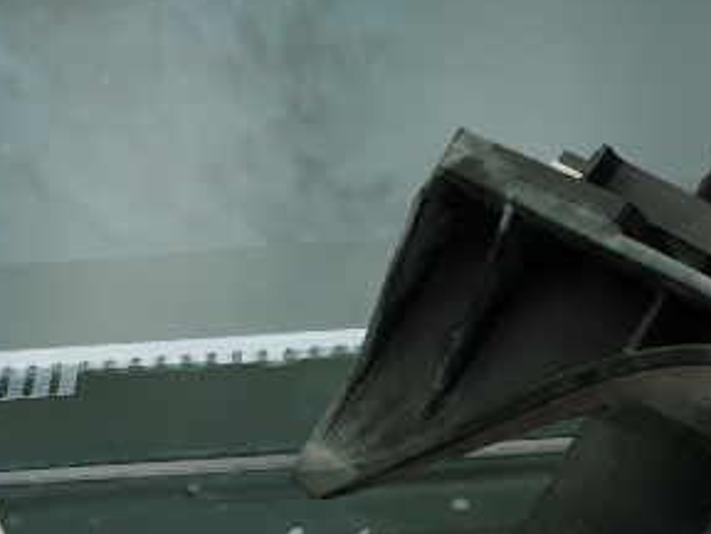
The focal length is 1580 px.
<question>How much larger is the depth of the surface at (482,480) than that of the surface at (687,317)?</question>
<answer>around 0.298 m</answer>
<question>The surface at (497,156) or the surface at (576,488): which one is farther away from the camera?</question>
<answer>the surface at (576,488)</answer>
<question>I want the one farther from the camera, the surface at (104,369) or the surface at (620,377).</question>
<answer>the surface at (104,369)</answer>
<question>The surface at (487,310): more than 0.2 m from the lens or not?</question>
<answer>yes</answer>
